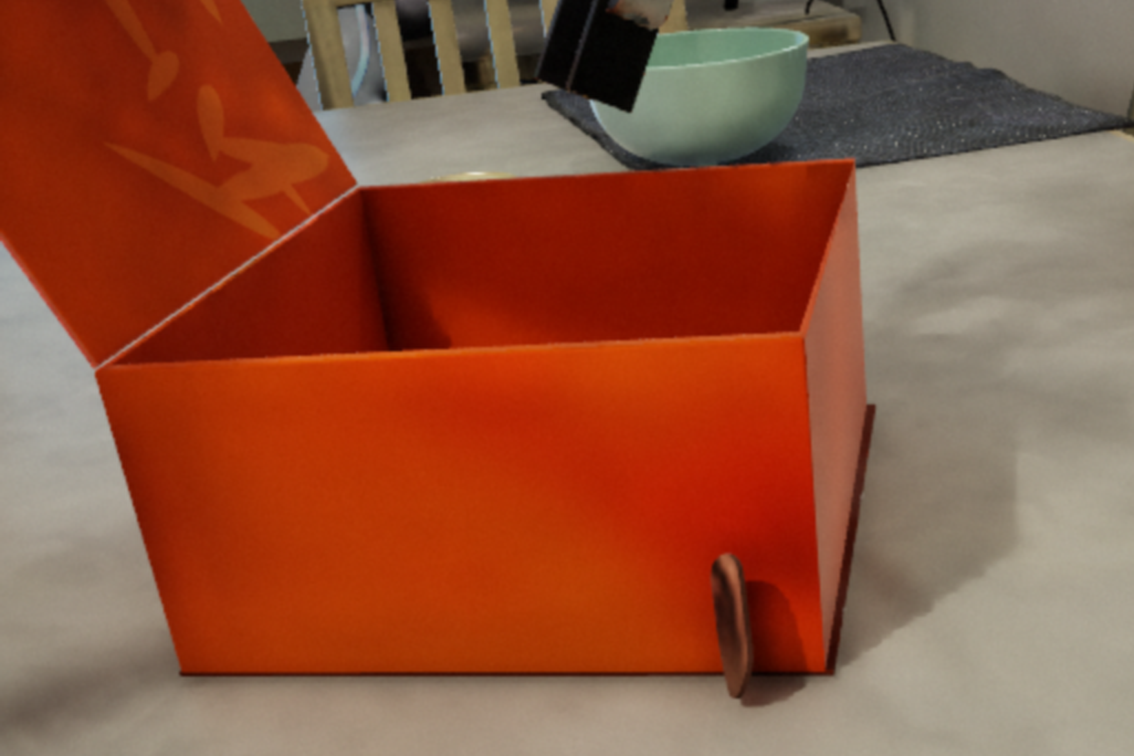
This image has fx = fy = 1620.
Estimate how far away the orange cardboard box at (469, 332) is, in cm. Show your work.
Physical size ≈ 24.2 cm
Edge pixels: (55, 316), (864, 349)
Apparent size = sqrt((864 - 55)^2 + (349 - 316)^2) = 810 px
Depth = focal length * physical size / apparent size = 1620 * 24.2 / 810 = 48.4 cm
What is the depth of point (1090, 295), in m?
0.751
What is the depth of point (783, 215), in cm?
61.1
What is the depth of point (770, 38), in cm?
110.0
